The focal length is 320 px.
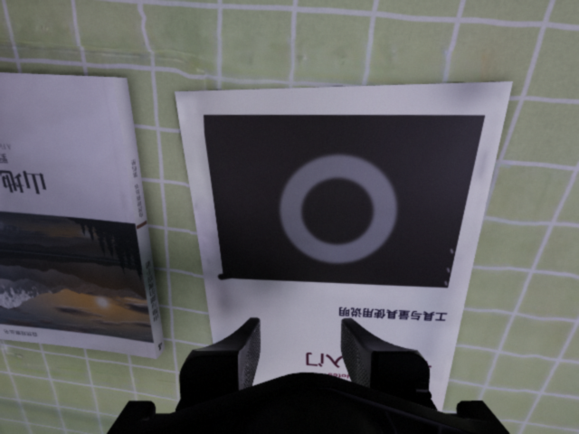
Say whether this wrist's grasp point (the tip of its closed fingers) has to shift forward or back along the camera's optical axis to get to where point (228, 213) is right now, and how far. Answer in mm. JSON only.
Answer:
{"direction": "forward", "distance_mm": 40}

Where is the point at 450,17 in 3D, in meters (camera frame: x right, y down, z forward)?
(0.093, -0.115, 0.186)

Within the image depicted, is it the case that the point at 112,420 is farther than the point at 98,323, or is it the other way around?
the point at 112,420

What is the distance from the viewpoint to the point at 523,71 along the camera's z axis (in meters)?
0.192

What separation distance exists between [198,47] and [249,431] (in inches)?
8.28

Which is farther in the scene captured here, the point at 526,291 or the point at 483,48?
the point at 526,291

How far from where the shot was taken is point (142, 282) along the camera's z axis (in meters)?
0.265

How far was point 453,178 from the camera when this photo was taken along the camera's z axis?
0.215 m

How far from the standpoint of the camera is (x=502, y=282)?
24.4cm

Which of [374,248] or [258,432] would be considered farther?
[374,248]

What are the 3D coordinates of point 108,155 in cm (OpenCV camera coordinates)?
(-12.8, -4.3, 22.8)

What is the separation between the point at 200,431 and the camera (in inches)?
4.67

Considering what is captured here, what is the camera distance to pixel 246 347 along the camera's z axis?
15.7cm

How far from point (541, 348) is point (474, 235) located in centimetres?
12.5

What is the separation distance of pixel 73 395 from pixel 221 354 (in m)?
0.332

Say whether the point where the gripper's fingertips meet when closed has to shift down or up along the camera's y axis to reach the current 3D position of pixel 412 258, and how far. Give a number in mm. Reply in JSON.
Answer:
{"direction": "up", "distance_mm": 44}

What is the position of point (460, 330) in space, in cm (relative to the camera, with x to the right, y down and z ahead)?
(13.9, 9.3, 26.3)

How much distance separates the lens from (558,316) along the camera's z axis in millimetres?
251

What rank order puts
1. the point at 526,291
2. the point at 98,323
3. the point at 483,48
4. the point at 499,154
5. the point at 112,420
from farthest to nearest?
the point at 112,420
the point at 98,323
the point at 526,291
the point at 499,154
the point at 483,48

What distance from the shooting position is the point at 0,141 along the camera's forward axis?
9.21 inches

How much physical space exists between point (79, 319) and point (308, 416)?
10.89 inches

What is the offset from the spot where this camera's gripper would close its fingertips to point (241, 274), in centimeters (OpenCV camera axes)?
(-4.6, -2.7, 5.9)

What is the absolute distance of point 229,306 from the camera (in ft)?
0.917

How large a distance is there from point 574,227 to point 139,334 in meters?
0.351

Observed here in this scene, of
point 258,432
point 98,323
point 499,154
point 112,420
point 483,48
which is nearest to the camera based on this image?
point 258,432

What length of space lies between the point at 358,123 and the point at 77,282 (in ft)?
0.862

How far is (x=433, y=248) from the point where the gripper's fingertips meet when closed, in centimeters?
11.5
